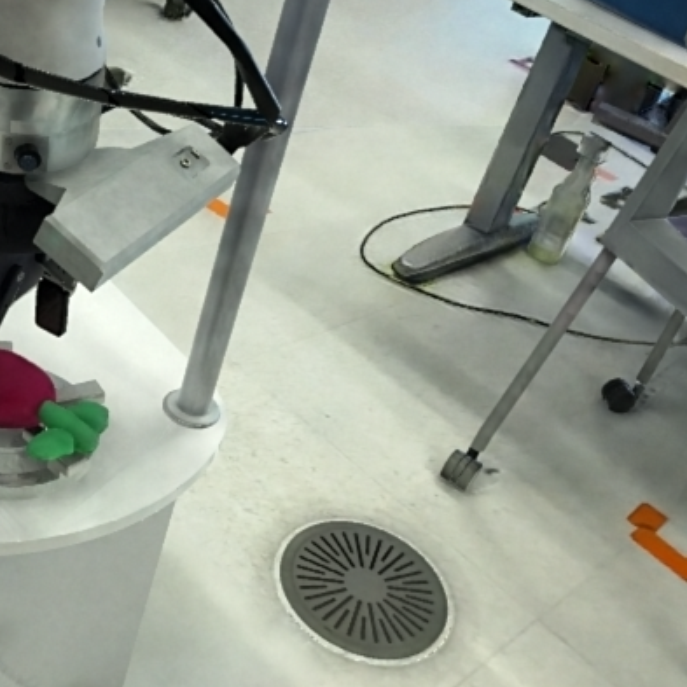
Comparing how far the pink plush beet located at 14,402 and the bottle located at 551,222 are from the camera, the nearer is the pink plush beet.
The straight-line distance between the pink plush beet located at 14,402 and the spot at 374,563 is 0.779 m.
The camera is separated from the spot at 326,591 by 1.244 m.
Looking at the spot at 374,563 and the spot at 102,76, the camera sits closer to the spot at 102,76.
Of the spot at 275,88 and the spot at 20,97, the one farther from the camera is the spot at 275,88.
The camera's distance to the spot at 95,21 comes out to 0.477 m.
